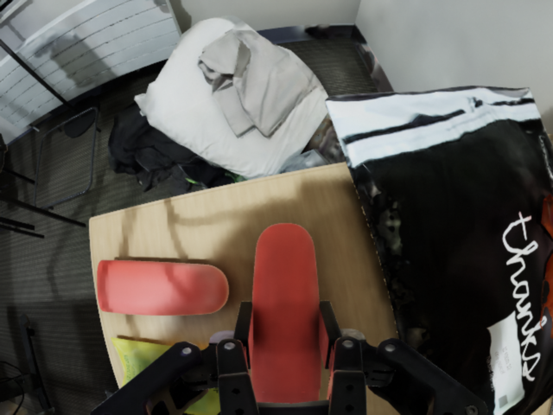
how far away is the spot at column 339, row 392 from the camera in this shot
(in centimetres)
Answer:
It's 6.7 cm away.
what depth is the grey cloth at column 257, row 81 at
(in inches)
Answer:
24.4 in from the camera.
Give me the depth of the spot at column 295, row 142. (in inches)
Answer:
Somewhere near 29.1 in.
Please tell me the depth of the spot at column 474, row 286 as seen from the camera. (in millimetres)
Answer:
Somewhere near 150 mm.
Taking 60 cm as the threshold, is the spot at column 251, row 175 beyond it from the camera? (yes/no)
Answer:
Yes.
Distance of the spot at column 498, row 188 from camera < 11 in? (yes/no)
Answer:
Yes.
